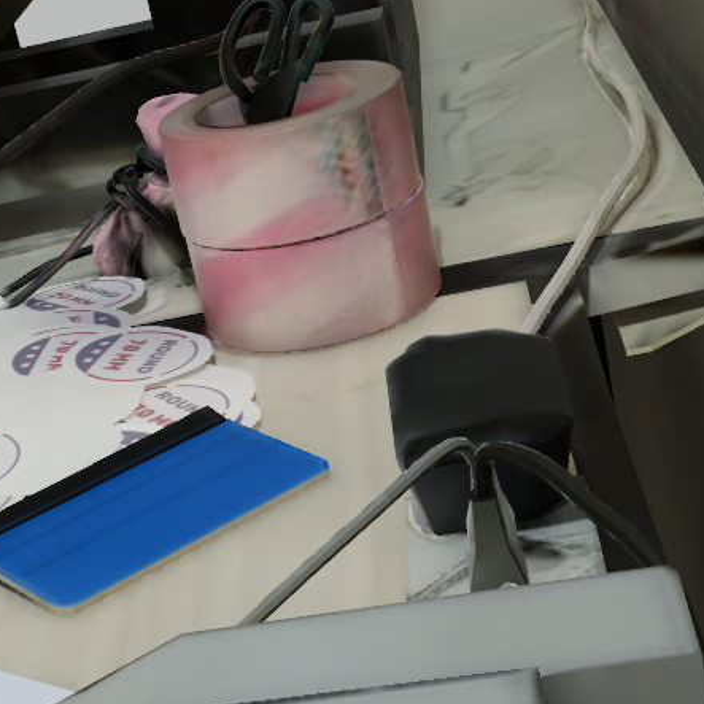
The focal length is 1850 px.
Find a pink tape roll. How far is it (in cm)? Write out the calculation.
Location: (221, 185)
Edge pixels: (170, 185), (411, 128)
Span in the image = sqrt((411 - 170)^2 + (185 - 128)^2) = 248 px
Actual span ≈ 11.3 cm
Depth = focal length * actual span / span in the image = 1850 * 11.3 / 248 = 84.3 cm
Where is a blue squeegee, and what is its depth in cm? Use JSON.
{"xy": [174, 480], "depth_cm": 74.3}
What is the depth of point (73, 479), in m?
0.757
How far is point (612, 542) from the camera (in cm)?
63.0
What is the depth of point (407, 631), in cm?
40.1
